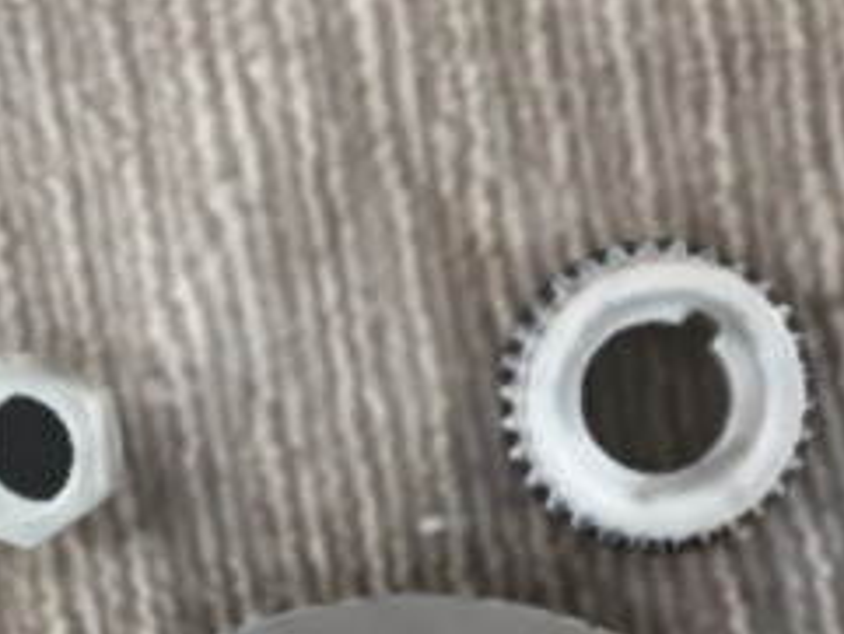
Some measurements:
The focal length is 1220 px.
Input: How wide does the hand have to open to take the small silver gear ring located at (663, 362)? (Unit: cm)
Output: 3.4 cm
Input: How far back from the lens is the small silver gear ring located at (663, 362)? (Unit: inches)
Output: 5.2 in
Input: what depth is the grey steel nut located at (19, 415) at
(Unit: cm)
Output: 13.9 cm
